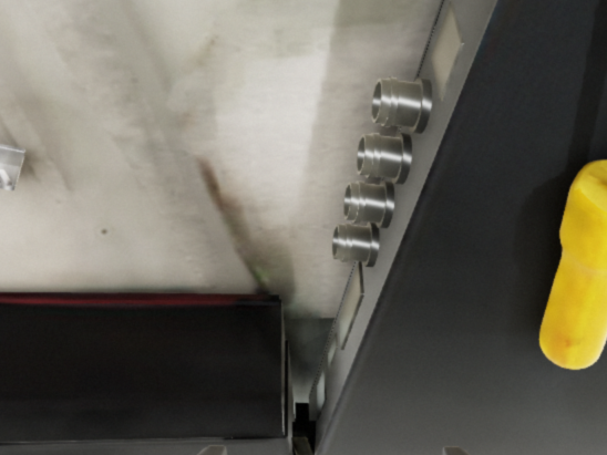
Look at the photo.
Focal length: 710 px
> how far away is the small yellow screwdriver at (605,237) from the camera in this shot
120 mm.
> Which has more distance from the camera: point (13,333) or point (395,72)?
Point (13,333).
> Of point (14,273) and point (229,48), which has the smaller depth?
Point (229,48).
